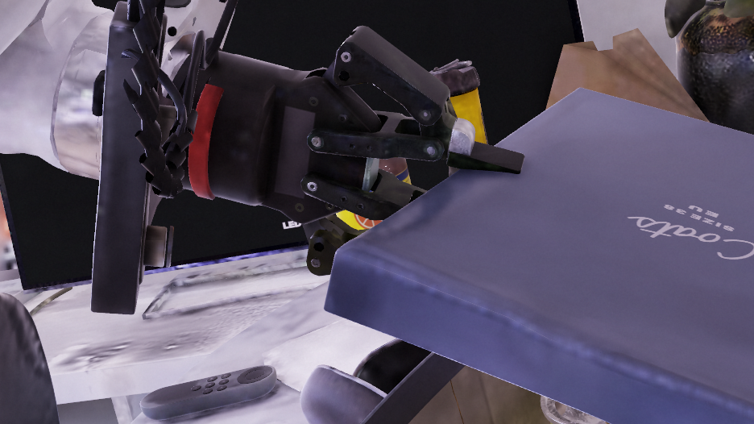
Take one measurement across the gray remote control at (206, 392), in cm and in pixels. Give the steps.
Actual size ≈ 11.0 cm
Endpoints: (141, 408), (276, 377)
Apparent size = √((276 - 141)² + (408 - 377)²) = 139 px
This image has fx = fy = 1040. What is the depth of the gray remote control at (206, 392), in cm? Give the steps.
Distance = focal length · actual size / apparent size = 1040 · 11.0 / 139 = 82.3 cm
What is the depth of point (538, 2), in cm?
146.0
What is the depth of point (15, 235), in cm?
165.4
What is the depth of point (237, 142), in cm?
50.8
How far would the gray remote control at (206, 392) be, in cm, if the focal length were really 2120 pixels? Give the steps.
Distance = focal length · actual size / apparent size = 2120 · 11.0 / 139 = 167.8 cm
